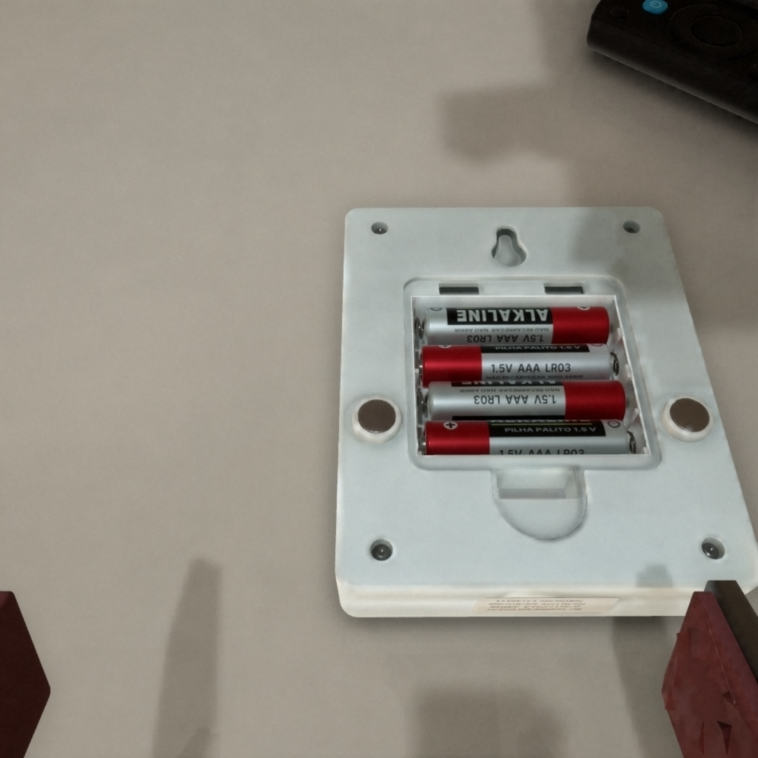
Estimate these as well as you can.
The lateral shift required before the jaws line up with the spot at (x=616, y=163) is 81mm right.
The distance from the fingertips to the spot at (x=565, y=231) is 123mm.
Counting only the direction the gripper points, the spot at (x=9, y=189) is ahead of the jaw tips by 164mm.
For alignment with the spot at (x=9, y=189), the direction of travel is left.
